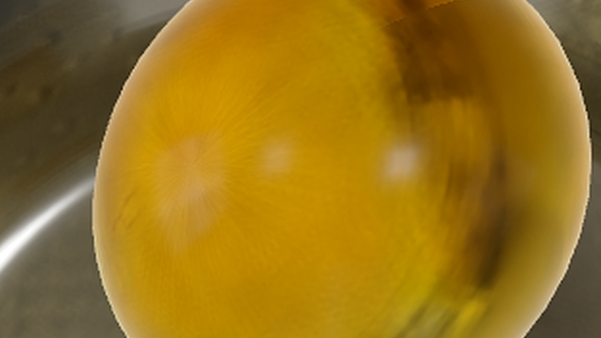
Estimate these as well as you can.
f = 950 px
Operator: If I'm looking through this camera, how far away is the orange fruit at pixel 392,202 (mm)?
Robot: about 117 mm
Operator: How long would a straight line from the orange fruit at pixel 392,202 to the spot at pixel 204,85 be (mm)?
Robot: about 30 mm
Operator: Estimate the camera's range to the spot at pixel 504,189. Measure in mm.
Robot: about 121 mm
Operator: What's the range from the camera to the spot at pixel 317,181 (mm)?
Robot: about 117 mm
